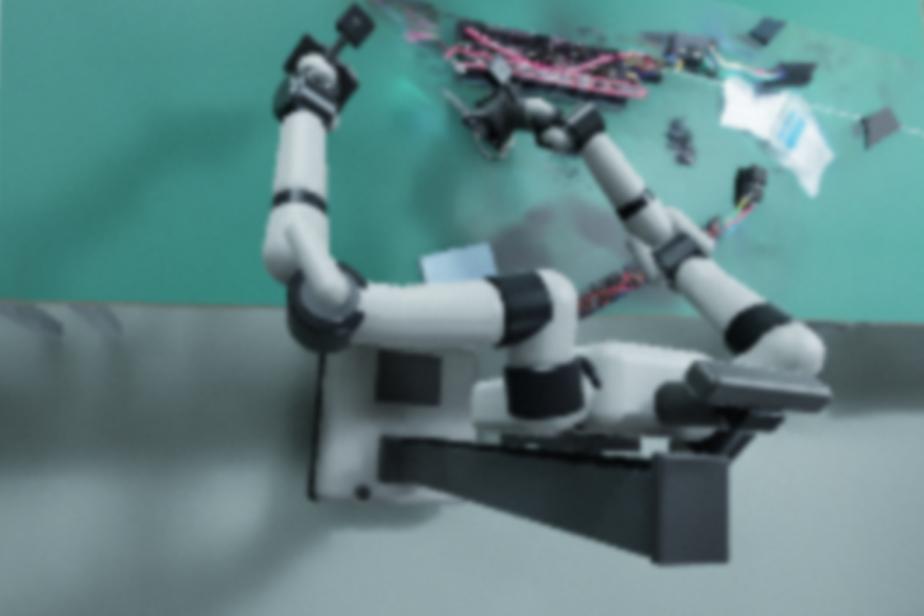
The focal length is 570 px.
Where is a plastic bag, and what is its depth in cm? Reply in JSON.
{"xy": [792, 124], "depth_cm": 147.1}
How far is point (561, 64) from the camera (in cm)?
120.4
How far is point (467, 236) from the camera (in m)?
1.109
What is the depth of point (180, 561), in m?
1.550
